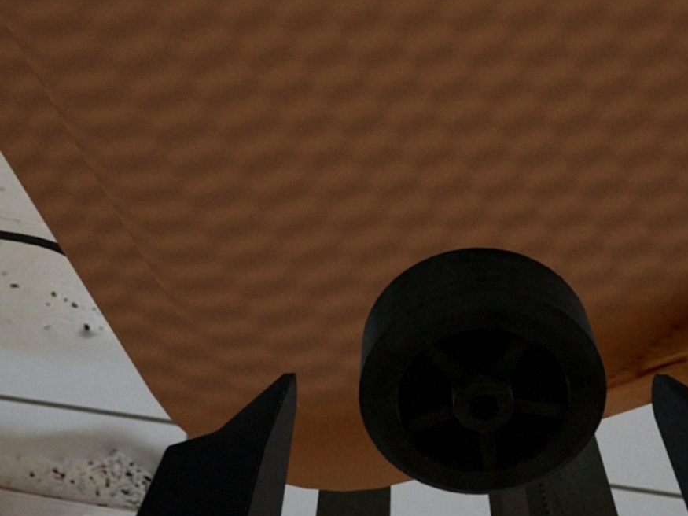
- how do i move the hand so it points straight at the point at x=660, y=174, left/right and up/down
Give it in cm.
- right 3.1 cm, then up 3.5 cm
- Is my end effector aligned on the point at x=130, y=278 inside 3 cm? Yes or no?
- no
- How much reach is still needed along the approach axis to get level with the point at x=660, y=174, in cm?
- 0.7 cm
- In the left-right direction, how far is the point at x=667, y=214 from the fingers, in cm?
- right 3.3 cm
- The point at x=667, y=214 — depth, in cm?
- 15.4 cm
- Given the gripper's current pointing direction, how far ahead of the fingertips is the point at x=130, y=278, in cm?
- 1.3 cm
